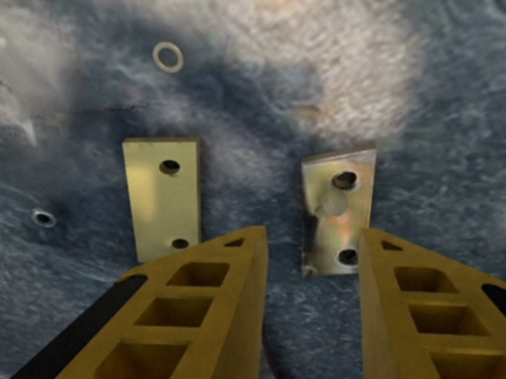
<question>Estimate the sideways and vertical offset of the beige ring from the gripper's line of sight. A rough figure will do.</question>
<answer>Left 2 in and up 2 in</answer>
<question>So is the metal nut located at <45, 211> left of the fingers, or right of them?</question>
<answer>Left</answer>
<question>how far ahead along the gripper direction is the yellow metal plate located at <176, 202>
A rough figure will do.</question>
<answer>About 1 in</answer>
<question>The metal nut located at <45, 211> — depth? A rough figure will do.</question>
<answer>About 5 in</answer>
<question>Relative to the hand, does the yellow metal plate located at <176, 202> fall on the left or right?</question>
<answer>Left</answer>
